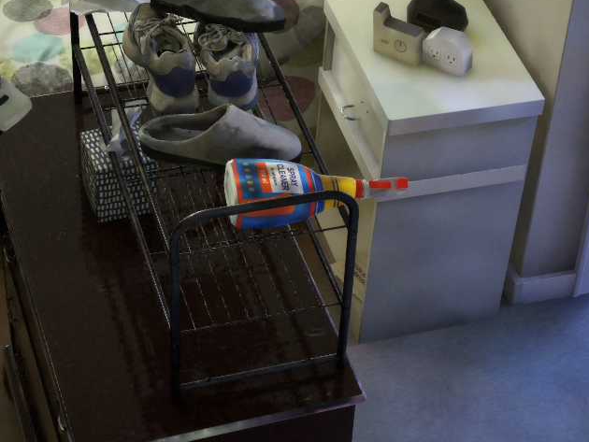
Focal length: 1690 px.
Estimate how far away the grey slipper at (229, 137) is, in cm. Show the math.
True span: about 23.5 cm
Edge pixels: (143, 151), (286, 129)
Apparent span = sqrt((286 - 143)^2 + (151 - 129)^2) = 145 px
Depth = focal length * true span / apparent span = 1690 * 23.5 / 145 = 273.9 cm
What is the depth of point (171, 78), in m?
2.79
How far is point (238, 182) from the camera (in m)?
2.61
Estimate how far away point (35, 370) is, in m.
3.28
